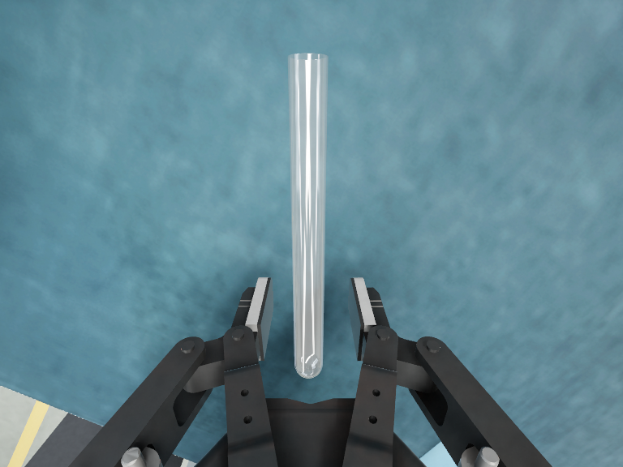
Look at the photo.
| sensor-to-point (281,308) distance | 22.0 centimetres |
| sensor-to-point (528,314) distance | 22.2 centimetres |
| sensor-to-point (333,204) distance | 19.3 centimetres |
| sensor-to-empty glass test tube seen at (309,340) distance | 20.4 centimetres |
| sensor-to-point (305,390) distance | 24.6 centimetres |
